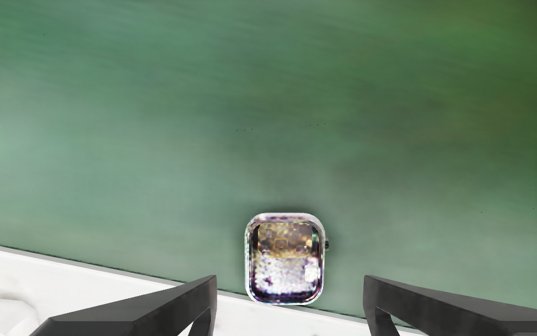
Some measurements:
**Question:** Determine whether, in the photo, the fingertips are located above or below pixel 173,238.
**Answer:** below

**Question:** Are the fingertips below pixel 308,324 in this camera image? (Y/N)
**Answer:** N

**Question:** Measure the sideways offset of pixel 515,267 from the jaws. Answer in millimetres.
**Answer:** right 120mm

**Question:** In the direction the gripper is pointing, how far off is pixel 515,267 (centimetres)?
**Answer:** approx. 3.4cm

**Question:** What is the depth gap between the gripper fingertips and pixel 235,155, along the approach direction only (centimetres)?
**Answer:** approx. 3.3cm

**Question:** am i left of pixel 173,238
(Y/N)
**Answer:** N

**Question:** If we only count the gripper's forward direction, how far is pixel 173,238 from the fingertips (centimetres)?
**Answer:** approx. 3.3cm

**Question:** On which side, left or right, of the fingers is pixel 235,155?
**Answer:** left

